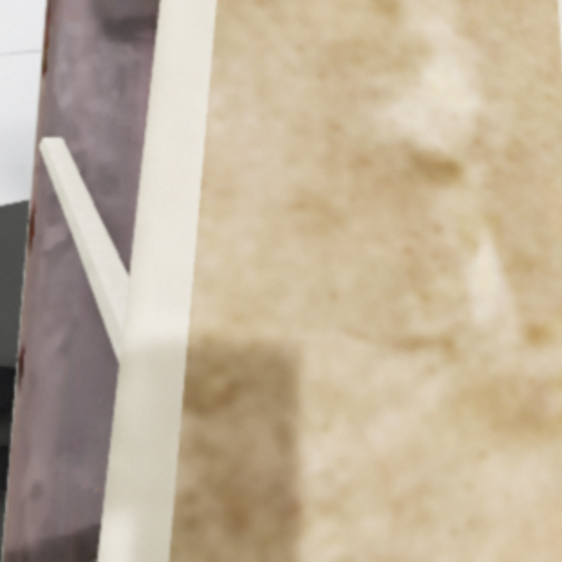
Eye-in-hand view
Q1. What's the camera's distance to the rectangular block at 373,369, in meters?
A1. ~0.094 meters.

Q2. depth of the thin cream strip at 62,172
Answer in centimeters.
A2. ~19.2 centimeters.

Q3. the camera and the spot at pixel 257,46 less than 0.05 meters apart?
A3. No.

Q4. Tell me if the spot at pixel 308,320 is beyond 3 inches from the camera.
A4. Yes.

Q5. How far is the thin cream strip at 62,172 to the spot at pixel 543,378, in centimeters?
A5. ~16.1 centimeters.

